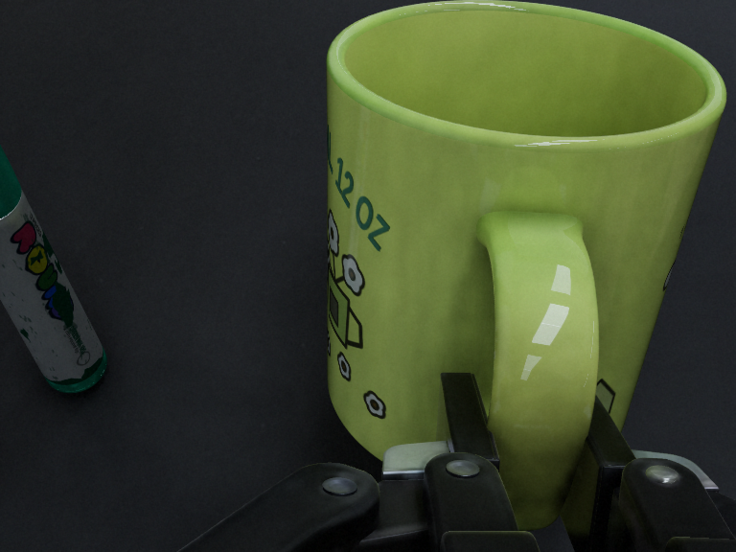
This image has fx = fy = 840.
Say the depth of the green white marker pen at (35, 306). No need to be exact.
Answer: Its depth is about 22 cm.
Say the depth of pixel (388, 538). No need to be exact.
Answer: Its depth is about 12 cm.
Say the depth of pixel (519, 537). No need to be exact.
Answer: Its depth is about 10 cm.
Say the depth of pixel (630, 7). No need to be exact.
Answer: Its depth is about 39 cm.
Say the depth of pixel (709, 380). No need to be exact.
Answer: Its depth is about 27 cm.
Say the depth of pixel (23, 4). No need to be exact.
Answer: Its depth is about 38 cm.
